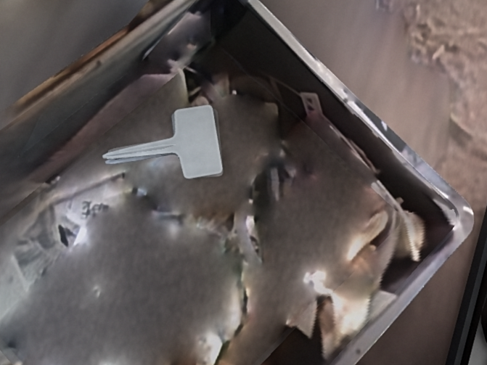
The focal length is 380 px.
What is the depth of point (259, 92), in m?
0.35
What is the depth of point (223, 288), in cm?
32.1
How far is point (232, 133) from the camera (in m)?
0.34
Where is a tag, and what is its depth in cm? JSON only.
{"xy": [205, 157], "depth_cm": 32.9}
